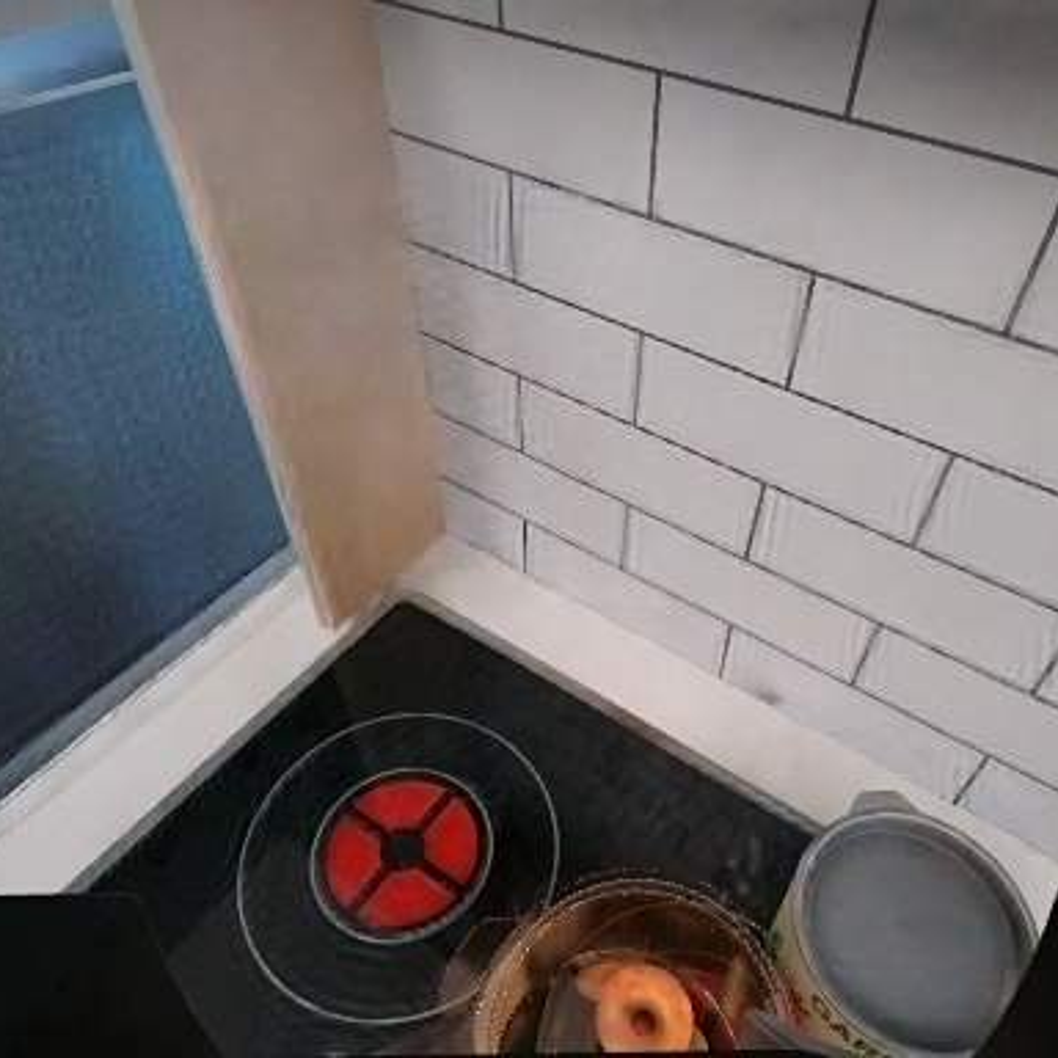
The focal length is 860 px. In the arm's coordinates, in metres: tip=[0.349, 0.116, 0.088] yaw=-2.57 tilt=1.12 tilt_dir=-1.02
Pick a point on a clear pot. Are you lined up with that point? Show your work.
Clear pot: pixel (475, 951)
Where the gripper would land if it went straight down: below the image
Gap right in the image ≈ -0.032 m
Gap up in the image ≈ 0.042 m
Image right, in the arm's axes = (cos(yaw), sin(yaw)) = (cos(-2.57), sin(-2.57)) = (-0.841, -0.541)
Image up, in the arm's axes = (-sin(yaw), cos(yaw)) = (0.541, -0.841)
Move = gap right × image right + gap up × image up = -0.032 × (-0.841, -0.541) + 0.042 × (0.541, -0.841) = (0.050, -0.018) m
Target = tip + move = (0.349, 0.116) + (0.050, -0.018) = (0.399, 0.098) m
Distance to move = √(0.050² + (-0.018)²) = 0.053 m
Lined up (within 0.02 m)? 0.053 ≥ 0.02, so no
